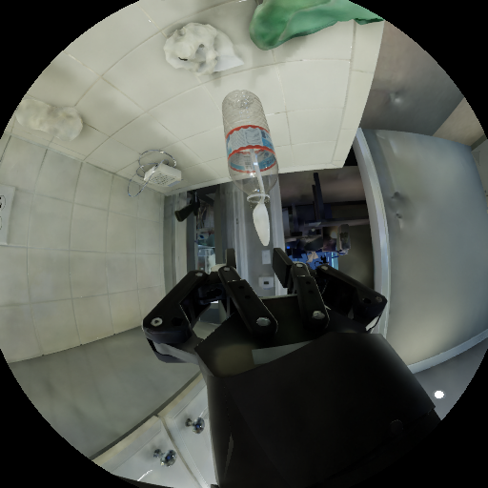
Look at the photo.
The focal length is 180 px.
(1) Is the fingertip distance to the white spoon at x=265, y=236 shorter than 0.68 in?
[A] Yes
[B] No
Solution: B
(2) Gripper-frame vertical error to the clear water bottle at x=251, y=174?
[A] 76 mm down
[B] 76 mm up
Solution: B
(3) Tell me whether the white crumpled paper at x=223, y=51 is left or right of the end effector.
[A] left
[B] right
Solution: A
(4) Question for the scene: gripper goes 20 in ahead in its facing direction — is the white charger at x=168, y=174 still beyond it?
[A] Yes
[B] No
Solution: B
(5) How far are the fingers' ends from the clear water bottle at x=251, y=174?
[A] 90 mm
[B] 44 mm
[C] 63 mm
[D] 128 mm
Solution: A
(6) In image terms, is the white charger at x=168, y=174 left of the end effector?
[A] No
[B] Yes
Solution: B
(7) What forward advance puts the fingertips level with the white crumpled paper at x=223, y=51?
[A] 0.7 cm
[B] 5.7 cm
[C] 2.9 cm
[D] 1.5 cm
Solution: B
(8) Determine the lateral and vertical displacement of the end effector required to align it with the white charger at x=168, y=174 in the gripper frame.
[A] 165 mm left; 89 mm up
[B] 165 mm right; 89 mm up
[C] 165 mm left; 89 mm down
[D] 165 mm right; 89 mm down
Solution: A
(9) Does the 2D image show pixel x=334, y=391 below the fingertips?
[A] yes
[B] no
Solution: A
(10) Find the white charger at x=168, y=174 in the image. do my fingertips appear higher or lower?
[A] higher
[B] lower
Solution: B
